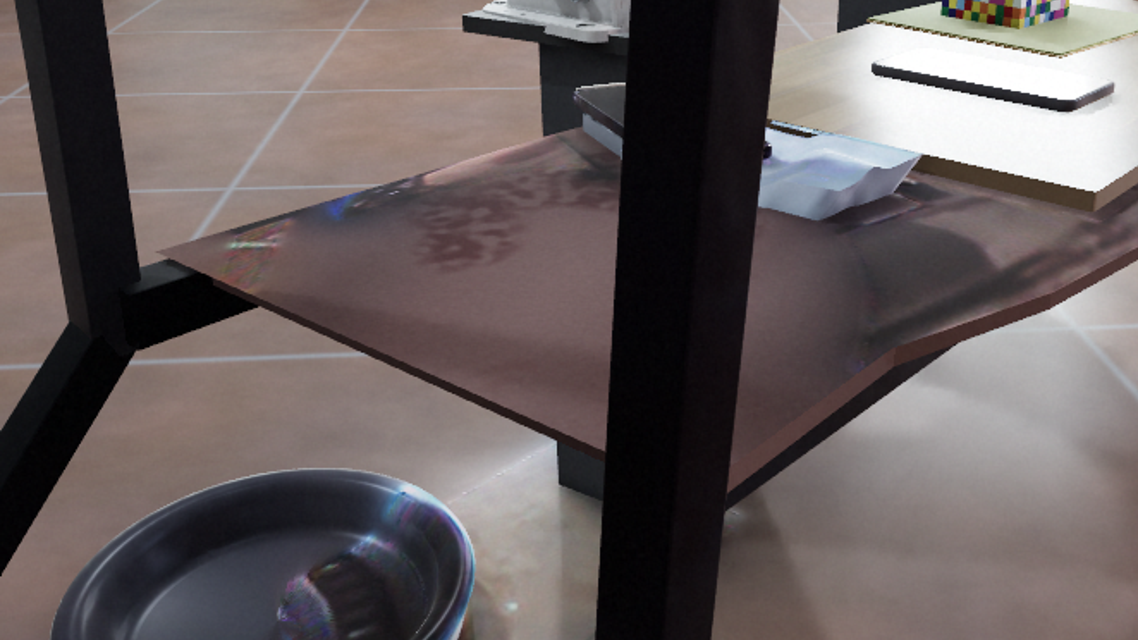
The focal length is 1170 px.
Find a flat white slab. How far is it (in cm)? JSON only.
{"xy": [1027, 83], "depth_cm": 80.7}
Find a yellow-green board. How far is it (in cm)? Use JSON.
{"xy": [1046, 38], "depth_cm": 96.0}
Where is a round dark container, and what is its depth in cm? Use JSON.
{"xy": [269, 596], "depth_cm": 100.4}
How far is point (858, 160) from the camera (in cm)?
65.1
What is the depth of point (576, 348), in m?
0.491
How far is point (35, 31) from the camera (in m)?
0.502
